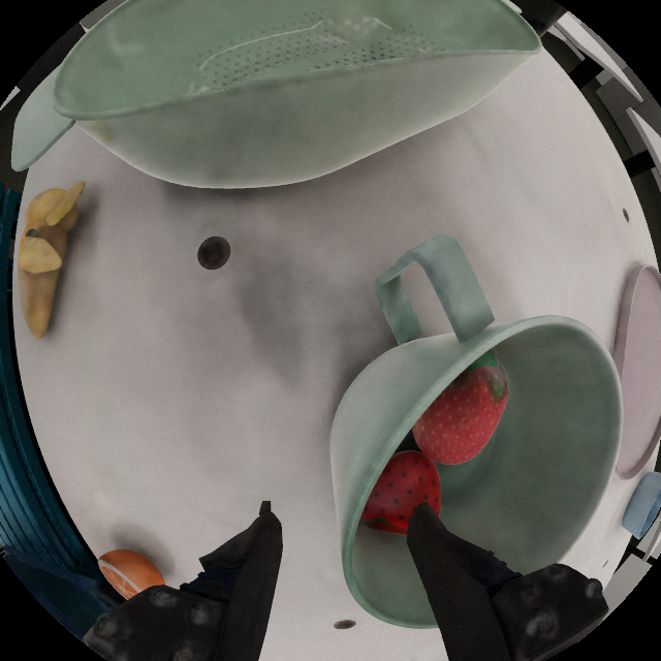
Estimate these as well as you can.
In this picture, the yellow toy @ column 37, row 308 is left of the gripper or right?
(A) left (B) right
Answer: (A) left
In this picture, the spot at pixel column 171, row 568 is left of the gripper or right?
(A) left (B) right
Answer: (A) left
In this picture, the spot at pixel column 55, row 262 is left of the gripper or right?
(A) left (B) right
Answer: (A) left
In this picture, the spot at pixel column 206, row 261 is left of the gripper or right?
(A) right (B) left
Answer: (B) left
Along the approach direction, how far must the gripper still advance to reach the spot at pixel column 171, row 568?
(A) 0.05m (B) 0.10m
Answer: (A) 0.05m
Find the depth of the yellow toy @ column 37, row 308.
(A) 0.10m (B) 0.06m
Answer: (A) 0.10m
Range to the spot at pixel column 206, row 261?
(A) 0.07m (B) 0.04m (C) 0.13m (D) 0.02m
Answer: (C) 0.13m
